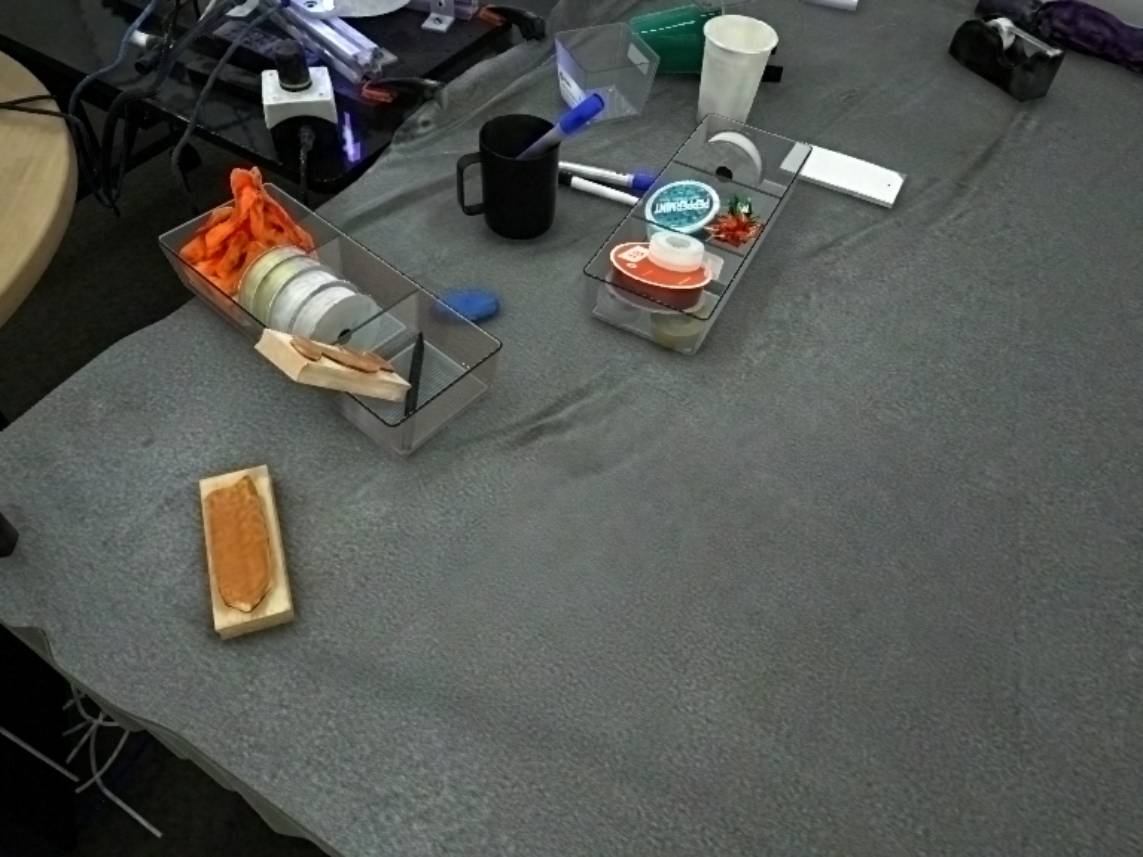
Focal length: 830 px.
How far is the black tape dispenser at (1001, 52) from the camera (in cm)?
116.8
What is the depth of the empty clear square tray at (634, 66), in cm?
107.3
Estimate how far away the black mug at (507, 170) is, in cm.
84.4
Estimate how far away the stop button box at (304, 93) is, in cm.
88.7
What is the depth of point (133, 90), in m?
1.002
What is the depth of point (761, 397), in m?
0.775
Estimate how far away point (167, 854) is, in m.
1.154
